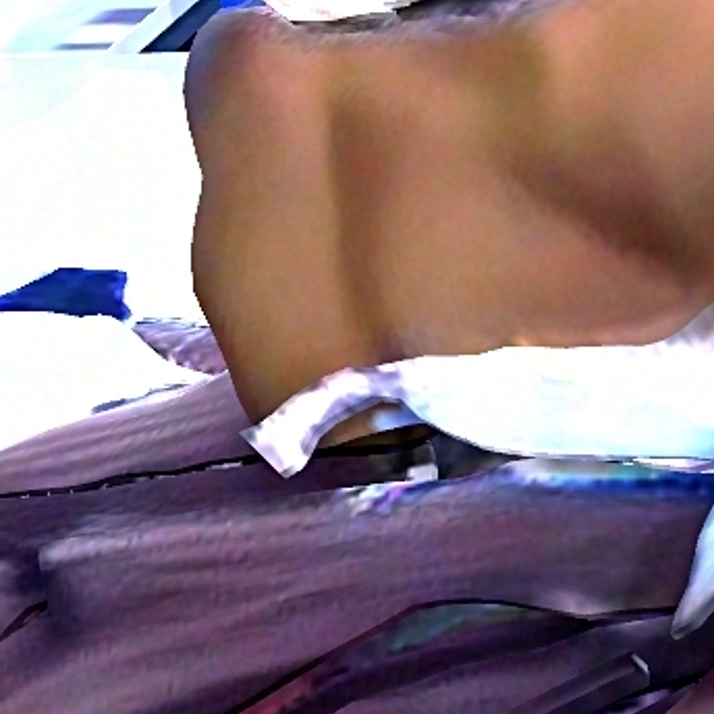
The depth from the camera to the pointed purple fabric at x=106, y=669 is 13.3 inches.
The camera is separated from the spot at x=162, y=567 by 13.5 inches.
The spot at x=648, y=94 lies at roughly 11.8 inches from the camera.
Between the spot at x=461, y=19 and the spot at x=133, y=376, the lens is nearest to the spot at x=461, y=19.
